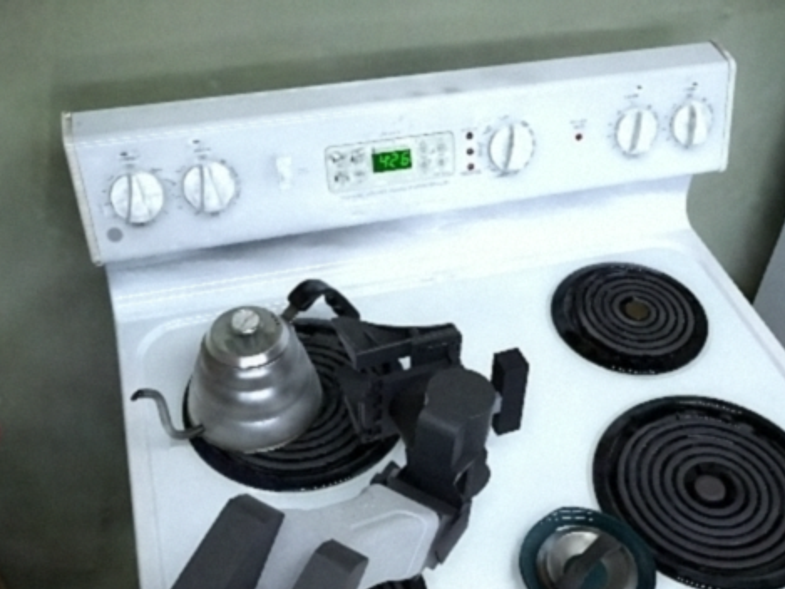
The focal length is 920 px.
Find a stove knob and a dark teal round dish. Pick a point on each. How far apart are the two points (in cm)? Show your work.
Stove knob: at (216, 181), depth ≈ 96.3 cm
Dark teal round dish: at (528, 556), depth ≈ 88.1 cm
Offset in the image plane ≈ 48.8 cm
Depth offset = 96.3 − 88.1 = 8.2 cm
Total distance = √(offset in the image plane² + depth offset²) = √(48.8² + 8.2²) = 49.5 cm
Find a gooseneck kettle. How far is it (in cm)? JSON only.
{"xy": [236, 409], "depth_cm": 91.3}
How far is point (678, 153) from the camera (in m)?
1.129
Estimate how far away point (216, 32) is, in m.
1.017
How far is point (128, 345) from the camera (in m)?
1.046
